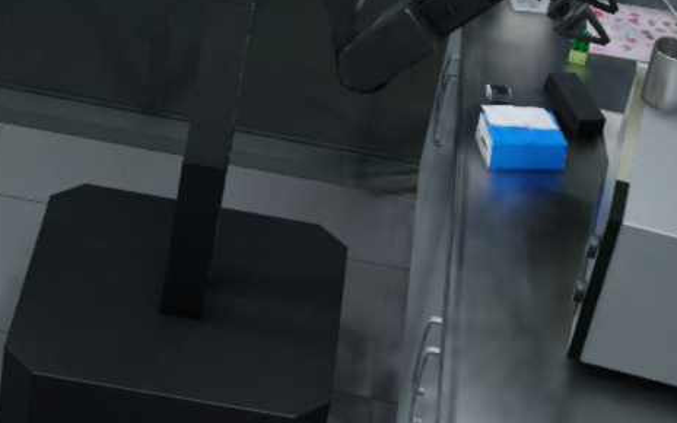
the blue tissue pack at (501, 132) distance to camera: 3.78 meters
depth at the black glasses case at (585, 117): 3.90 meters
camera range gap pixel (193, 234) over pixel (492, 404): 0.80 meters
pixel (26, 304) depth estimate: 4.14 meters
